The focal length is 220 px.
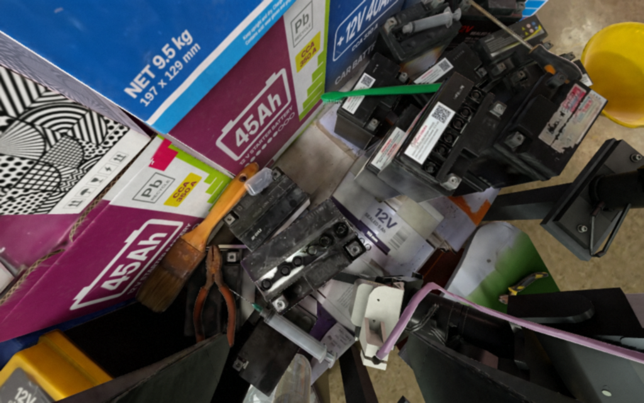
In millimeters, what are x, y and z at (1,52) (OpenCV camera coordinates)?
(-135, -63, 92)

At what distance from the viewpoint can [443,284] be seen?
547 mm

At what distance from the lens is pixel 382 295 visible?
215 millimetres

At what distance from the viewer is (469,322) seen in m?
0.23

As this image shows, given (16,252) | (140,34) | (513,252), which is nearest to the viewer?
(140,34)

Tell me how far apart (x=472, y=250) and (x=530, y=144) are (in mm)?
302

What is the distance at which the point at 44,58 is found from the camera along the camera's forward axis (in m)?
0.09

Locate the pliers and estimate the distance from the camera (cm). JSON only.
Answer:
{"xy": [215, 264], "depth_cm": 29.1}

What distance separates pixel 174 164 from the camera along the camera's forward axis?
201 millimetres

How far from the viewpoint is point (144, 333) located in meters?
0.26

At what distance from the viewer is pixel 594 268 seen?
2.463ft

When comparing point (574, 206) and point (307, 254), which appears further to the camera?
point (574, 206)

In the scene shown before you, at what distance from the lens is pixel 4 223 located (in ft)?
0.54

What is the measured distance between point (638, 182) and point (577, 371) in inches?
14.76

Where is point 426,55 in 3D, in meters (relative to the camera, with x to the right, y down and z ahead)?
(0.185, -0.258, 0.387)

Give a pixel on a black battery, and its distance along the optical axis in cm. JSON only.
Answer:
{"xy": [288, 252], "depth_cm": 22.0}

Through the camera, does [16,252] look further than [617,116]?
No

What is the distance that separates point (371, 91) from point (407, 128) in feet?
0.26

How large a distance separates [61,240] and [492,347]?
1.235 ft
